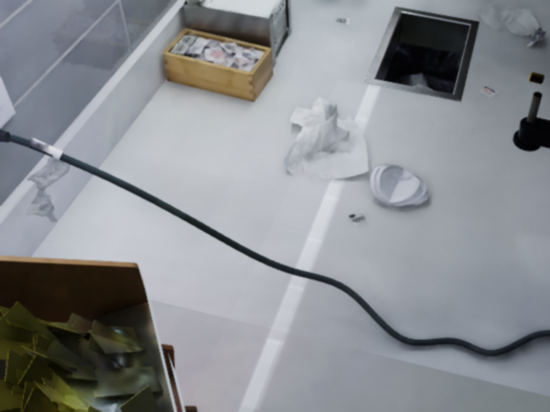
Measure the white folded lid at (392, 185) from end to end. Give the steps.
True size ≈ 9.1 cm
Edges: (370, 185), (426, 185)
Apparent size = 426 - 370 = 56 px
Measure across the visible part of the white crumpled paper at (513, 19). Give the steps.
True size ≈ 13.0 cm
Edges: (479, 14), (539, 24)
Apparent size = √((539 - 479)² + (24 - 14)²) = 61 px
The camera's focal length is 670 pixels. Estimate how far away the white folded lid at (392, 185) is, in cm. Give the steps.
Distance = focal length × true size / apparent size = 670 × 9.1 / 56 = 108.9 cm
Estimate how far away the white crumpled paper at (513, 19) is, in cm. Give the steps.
Distance = focal length × true size / apparent size = 670 × 13.0 / 61 = 142.8 cm
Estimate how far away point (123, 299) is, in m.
0.58
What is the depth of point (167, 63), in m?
1.21
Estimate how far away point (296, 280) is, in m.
0.95
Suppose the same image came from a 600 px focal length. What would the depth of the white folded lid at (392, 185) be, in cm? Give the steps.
Distance = focal length × true size / apparent size = 600 × 9.1 / 56 = 97.5 cm
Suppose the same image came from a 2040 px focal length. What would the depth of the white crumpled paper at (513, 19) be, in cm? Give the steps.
Distance = focal length × true size / apparent size = 2040 × 13.0 / 61 = 434.8 cm
